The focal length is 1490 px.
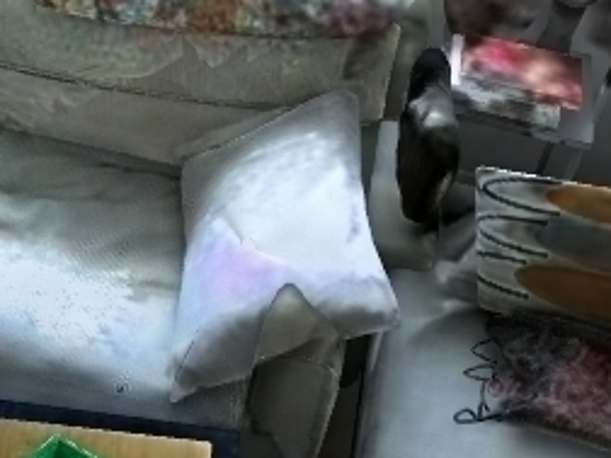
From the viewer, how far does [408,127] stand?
260.9 centimetres

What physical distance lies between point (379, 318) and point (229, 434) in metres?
0.29

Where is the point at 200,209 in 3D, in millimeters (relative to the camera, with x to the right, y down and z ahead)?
(-183, -34, 2576)

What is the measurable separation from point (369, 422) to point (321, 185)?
0.40 m

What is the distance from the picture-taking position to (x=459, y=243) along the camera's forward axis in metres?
2.63

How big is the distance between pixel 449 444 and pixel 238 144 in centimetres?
65.5

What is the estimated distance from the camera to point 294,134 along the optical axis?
2.57 meters

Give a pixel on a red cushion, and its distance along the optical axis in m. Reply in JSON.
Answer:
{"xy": [590, 384], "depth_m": 2.383}

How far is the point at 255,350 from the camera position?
92.21 inches

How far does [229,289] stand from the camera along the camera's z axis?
2402 mm

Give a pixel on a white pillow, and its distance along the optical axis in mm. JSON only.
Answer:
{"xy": [243, 192], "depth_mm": 2516}

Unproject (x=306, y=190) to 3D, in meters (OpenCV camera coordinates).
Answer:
(0.002, -0.065, 2.474)

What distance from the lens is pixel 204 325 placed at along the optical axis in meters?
2.38

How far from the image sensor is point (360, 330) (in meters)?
2.33

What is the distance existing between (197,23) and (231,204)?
330 mm

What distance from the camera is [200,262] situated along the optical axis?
2475mm

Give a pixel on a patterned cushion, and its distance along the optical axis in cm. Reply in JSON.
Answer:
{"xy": [590, 258], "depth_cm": 247.2}
